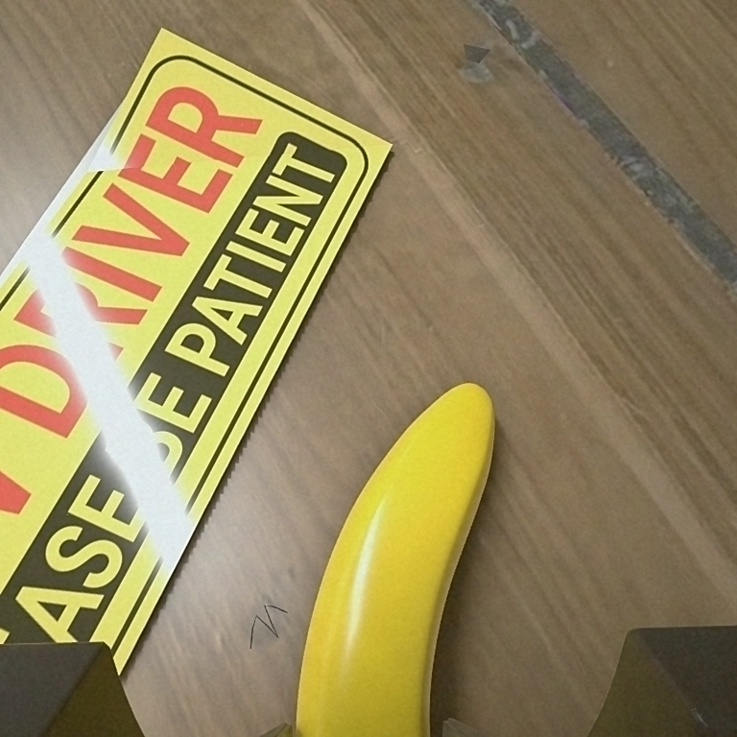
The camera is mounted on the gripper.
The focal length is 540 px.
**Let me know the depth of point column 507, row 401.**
About 19.1 cm from the camera.

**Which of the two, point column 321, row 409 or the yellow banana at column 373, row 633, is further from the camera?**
Point column 321, row 409, by depth.

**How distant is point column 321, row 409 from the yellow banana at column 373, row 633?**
Roughly 7.6 cm.

